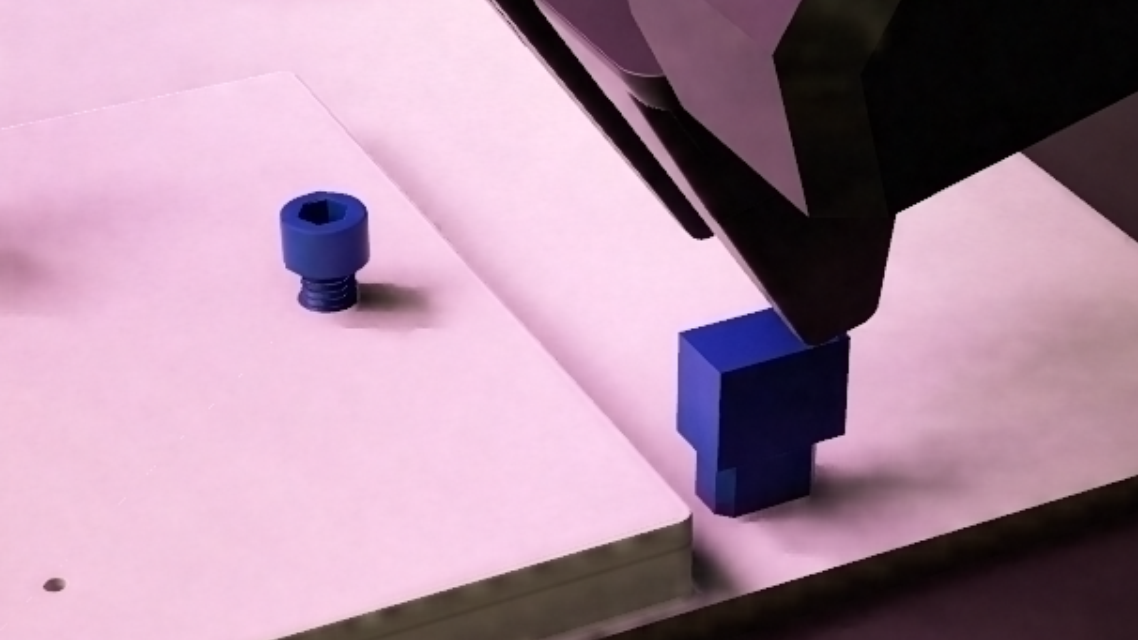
**To grasp the small blue bolt at <323, 239>, what opening width is needed, in cm? Digits only.**
1.3

**Depth estimate for the small blue bolt at <323, 239>, please. (Unit: cm) Digits only.**
40.2

**What's the overall length of the small blue bolt at <323, 239>, in cm? Digits only.**
1.8

**how far away is the blue rectangular block at <770, 415> from the small blue bolt at <323, 239>
(Unit: cm) Digits only.**
7.2

